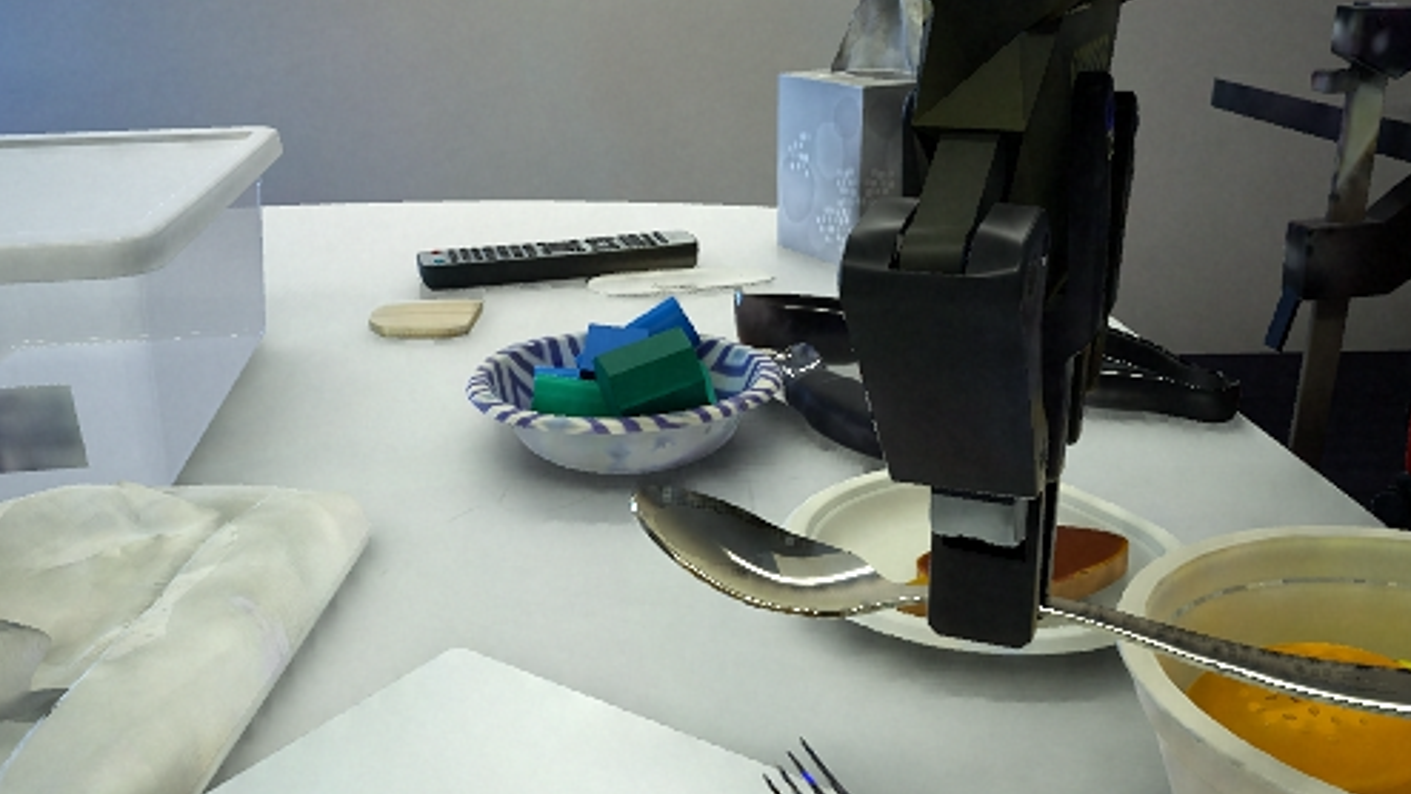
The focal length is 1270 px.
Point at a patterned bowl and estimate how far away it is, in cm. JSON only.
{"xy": [564, 441], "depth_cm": 56.2}
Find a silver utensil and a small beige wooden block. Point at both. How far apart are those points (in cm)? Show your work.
Silver utensil: pixel (712, 544), depth ~ 29.5 cm
Small beige wooden block: pixel (415, 321), depth ~ 80.1 cm
Difference across the image ~ 22.2 cm
Depth difference = 80.1 - 29.5 = 50.6 cm
Distance = sqrt(difference across the image**2 + depth difference**2) = sqrt(22.2**2 + 50.6**2) = 55.3 cm
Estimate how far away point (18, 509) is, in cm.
42.5
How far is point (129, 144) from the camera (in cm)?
74.8
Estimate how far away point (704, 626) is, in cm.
45.1
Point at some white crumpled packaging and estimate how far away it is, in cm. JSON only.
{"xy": [78, 561], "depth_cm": 42.5}
